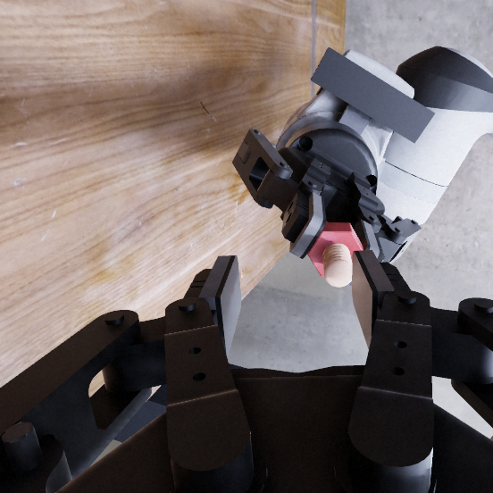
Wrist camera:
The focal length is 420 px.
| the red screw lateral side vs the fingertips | right |
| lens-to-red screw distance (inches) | 7 |
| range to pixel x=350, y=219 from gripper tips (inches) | 4 |
